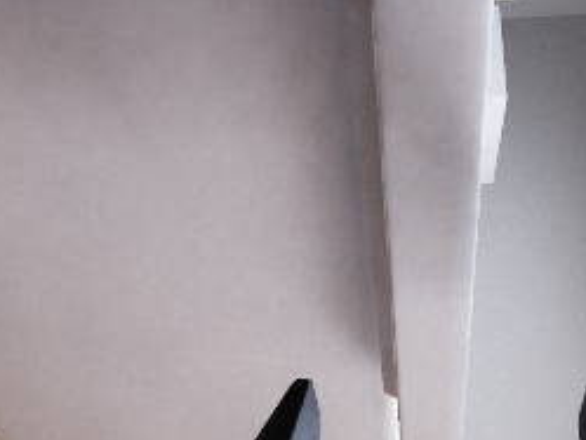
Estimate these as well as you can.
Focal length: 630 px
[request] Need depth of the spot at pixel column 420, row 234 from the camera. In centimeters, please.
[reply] 11.4
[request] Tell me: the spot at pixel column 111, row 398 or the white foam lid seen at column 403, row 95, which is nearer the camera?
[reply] white foam lid seen at column 403, row 95
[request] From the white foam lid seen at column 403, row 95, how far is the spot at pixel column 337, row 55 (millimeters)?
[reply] 38
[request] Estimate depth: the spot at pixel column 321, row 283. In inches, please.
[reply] 6.9
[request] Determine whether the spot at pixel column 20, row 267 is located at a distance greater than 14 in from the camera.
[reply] no
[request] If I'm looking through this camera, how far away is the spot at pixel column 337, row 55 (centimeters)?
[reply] 13.2
